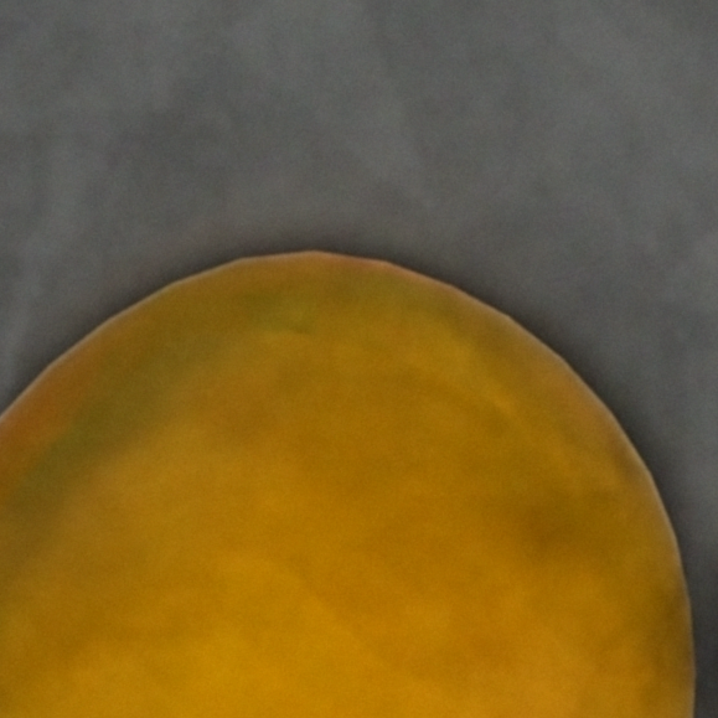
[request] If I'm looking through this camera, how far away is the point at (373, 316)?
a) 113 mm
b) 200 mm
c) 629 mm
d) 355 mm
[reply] a
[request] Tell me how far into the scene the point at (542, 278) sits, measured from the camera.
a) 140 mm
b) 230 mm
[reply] a
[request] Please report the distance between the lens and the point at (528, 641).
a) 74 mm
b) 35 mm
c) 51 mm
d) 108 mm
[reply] d
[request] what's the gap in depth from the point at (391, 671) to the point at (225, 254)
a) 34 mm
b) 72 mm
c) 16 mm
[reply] a
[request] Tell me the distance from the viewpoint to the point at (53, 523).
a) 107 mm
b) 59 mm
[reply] a
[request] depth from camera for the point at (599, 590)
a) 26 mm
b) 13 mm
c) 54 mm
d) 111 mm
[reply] d
